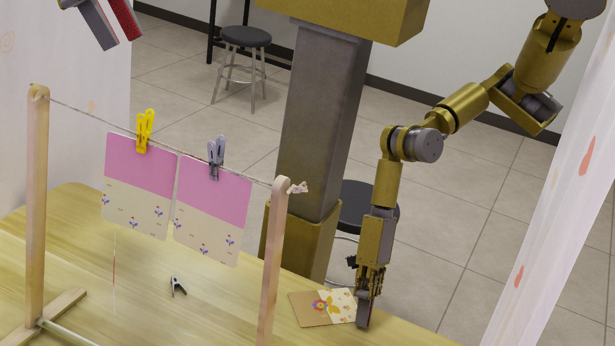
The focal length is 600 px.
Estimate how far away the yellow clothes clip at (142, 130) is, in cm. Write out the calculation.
Actual size ≈ 5.4 cm
Endpoints: (139, 152), (146, 109)
Apparent size = √((146 - 139)² + (152 - 109)²) = 44 px
Distance = focal length · actual size / apparent size = 600 · 5.4 / 44 = 73.6 cm
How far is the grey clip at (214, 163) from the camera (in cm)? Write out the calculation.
Actual size ≈ 5.3 cm
Endpoints: (213, 180), (216, 136)
Apparent size = √((216 - 213)² + (180 - 136)²) = 44 px
Distance = focal length · actual size / apparent size = 600 · 5.3 / 44 = 72.3 cm
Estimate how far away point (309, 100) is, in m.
1.197
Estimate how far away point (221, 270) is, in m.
1.236
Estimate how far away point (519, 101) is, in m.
1.199
